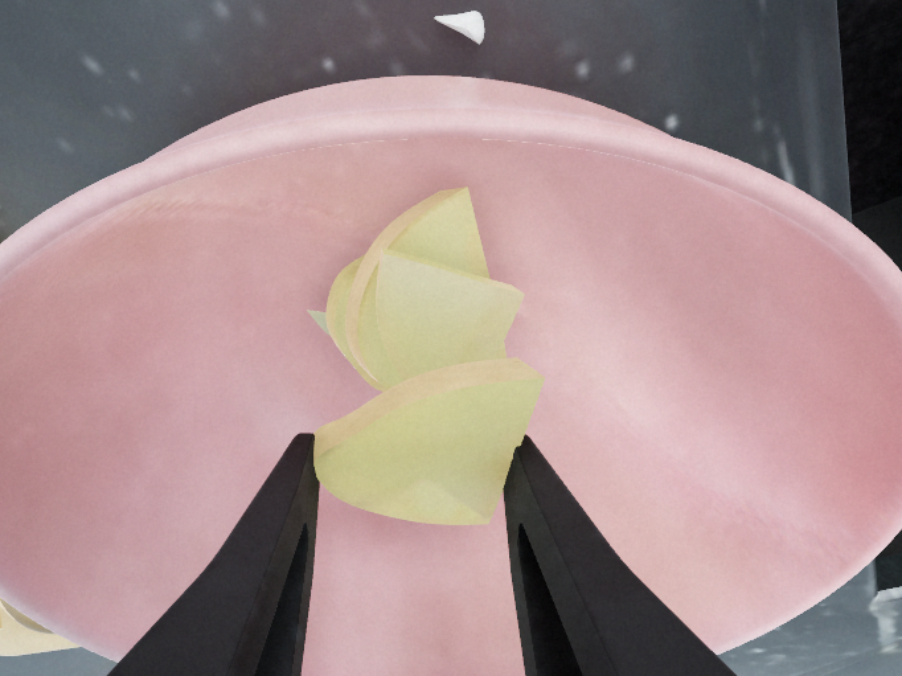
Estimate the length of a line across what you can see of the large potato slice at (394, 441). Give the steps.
Actual size ≈ 3.7 cm
Edges: (314, 441), (522, 441)
Apparent size = 522 - 314 = 208 px
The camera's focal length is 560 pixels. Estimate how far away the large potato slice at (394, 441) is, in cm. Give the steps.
Distance = focal length · actual size / apparent size = 560 · 3.7 / 208 = 10.0 cm
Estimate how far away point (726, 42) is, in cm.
11.3
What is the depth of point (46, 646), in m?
0.27
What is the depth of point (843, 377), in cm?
8.4
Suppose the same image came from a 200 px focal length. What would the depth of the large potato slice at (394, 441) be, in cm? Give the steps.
Distance = focal length · actual size / apparent size = 200 · 3.7 / 208 = 3.6 cm
